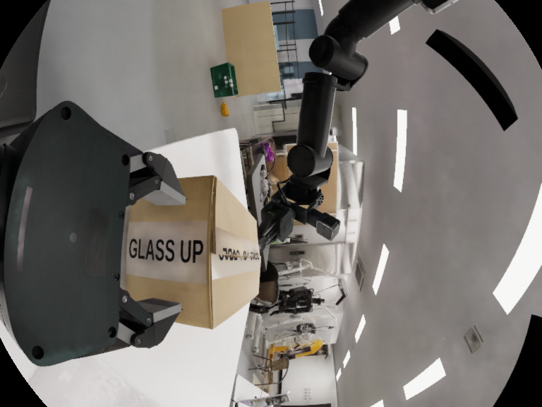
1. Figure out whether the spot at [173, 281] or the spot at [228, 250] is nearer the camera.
the spot at [173, 281]
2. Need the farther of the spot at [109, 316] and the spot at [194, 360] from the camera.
the spot at [194, 360]
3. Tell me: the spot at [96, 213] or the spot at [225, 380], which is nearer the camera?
the spot at [96, 213]
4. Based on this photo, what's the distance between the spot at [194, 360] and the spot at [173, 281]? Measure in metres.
0.230 m
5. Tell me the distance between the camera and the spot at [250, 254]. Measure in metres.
0.310 m
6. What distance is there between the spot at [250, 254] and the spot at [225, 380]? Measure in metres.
0.370 m
